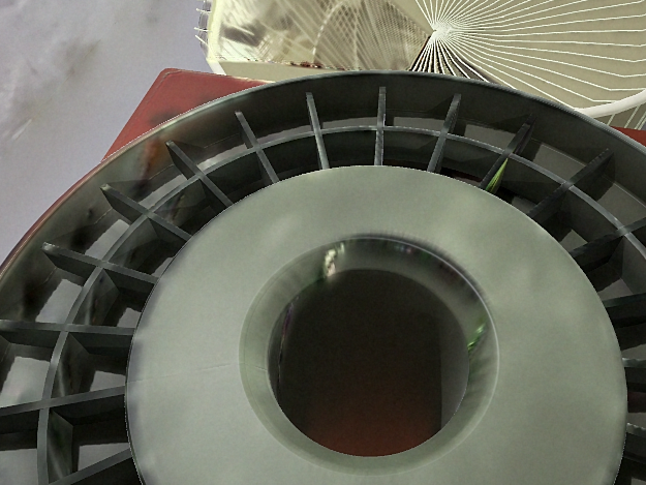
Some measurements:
- Compute the depth of the spot at (310, 423) in camera coordinates. Answer in mm. Answer in JSON.
- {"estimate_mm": 142}
- distance from camera to the spot at (293, 334), in mm? Answer in JSON.
- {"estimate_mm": 108}
- From where this photo was taken, how far away is the spot at (641, 229), in mm? Answer in JSON.
- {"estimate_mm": 103}
- Is the camera closer to the spot at (387, 304) than to the spot at (355, 473)? Answer in JSON.
- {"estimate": false}
- Say the depth of the spot at (608, 449). Answer in mm. Answer in JSON.
- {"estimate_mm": 77}
- What depth would a depth sensor at the camera report for the spot at (256, 482), in mm? Answer in JSON.
- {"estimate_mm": 78}
